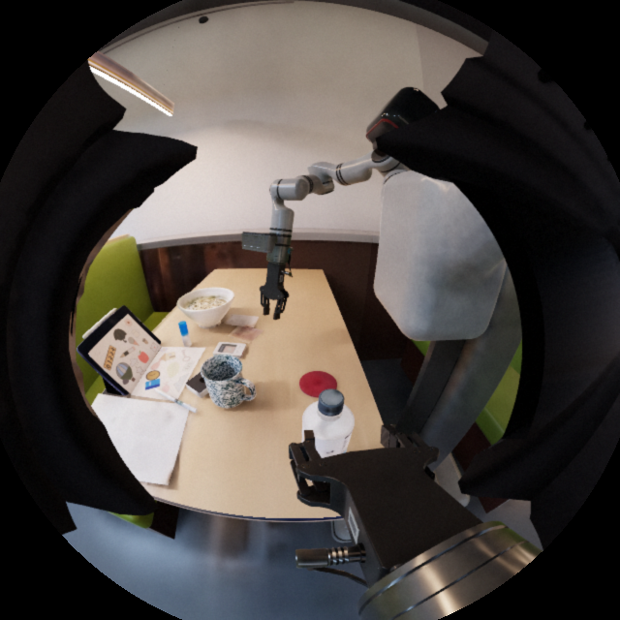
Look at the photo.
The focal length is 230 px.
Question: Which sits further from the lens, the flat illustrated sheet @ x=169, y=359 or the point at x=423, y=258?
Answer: flat illustrated sheet @ x=169, y=359

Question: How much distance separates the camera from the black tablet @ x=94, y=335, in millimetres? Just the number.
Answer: 414

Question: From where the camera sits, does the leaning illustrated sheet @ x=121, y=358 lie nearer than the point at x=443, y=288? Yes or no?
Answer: No

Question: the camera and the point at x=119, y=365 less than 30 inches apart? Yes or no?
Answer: Yes

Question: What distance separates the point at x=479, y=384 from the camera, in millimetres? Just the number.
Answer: 396

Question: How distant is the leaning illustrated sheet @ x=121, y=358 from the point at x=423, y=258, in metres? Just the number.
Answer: 0.706

